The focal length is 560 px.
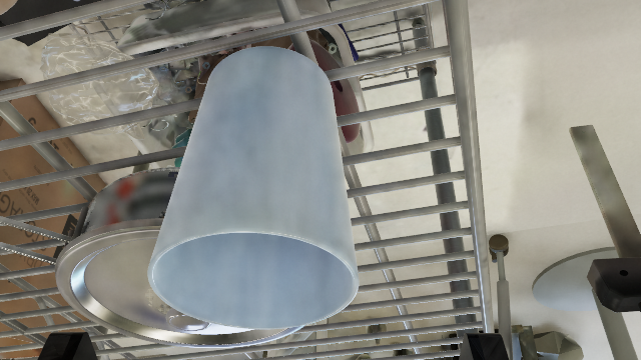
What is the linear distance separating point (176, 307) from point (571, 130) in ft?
1.221

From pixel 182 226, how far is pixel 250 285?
0.044 m

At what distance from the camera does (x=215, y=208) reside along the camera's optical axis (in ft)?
0.389

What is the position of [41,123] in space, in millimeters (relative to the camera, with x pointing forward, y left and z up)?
(1151, 571, 116)

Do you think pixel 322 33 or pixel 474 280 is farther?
pixel 474 280

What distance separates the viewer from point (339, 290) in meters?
0.144

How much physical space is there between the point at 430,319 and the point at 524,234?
1.898 feet

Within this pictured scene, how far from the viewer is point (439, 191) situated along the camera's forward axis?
0.763 m

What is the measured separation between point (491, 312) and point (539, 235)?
4.470 feet

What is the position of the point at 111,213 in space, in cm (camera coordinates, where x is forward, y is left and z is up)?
(18.9, 7.0, -1.1)

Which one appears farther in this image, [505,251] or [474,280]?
[474,280]

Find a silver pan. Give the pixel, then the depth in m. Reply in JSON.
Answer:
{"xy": [140, 198], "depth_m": 0.190}

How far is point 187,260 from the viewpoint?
0.149m

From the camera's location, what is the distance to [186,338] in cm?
24.9

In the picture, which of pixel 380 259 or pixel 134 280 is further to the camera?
pixel 380 259

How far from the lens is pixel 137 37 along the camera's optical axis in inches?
30.89

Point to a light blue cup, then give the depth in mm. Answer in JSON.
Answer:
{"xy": [271, 186], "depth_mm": 122}

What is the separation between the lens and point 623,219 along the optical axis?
373 millimetres

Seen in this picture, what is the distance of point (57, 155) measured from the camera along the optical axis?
0.683 ft
